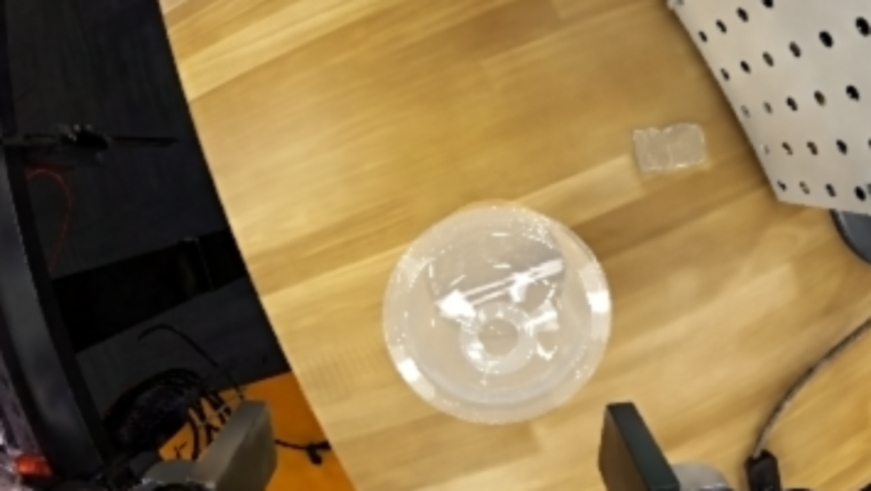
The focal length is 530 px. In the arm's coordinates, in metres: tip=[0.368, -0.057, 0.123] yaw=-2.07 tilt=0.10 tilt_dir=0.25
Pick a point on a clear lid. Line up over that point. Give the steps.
Clear lid: pixel (538, 303)
Spot straight below the gripper: (451, 347)
Offset right in the image ≈ 0.032 m
Offset up in the image ≈ 0.019 m
Image right, in the arm's axes = (cos(yaw), sin(yaw)) = (cos(-2.07), sin(-2.07)) = (-0.479, -0.878)
Image up, in the arm's axes = (-sin(yaw), cos(yaw)) = (0.878, -0.479)
Move = offset right · image right + offset up · image up = 0.032 · (-0.479, -0.878) + 0.019 · (0.878, -0.479) = (0.001, -0.037) m
Target = tip + move = (0.368, -0.057) + (0.001, -0.037) = (0.369, -0.094) m
Distance to move = √(0.001² + (-0.037)²) = 0.037 m
Lined up before the move (within 0.02 m)? 0.037 ≥ 0.02, so no
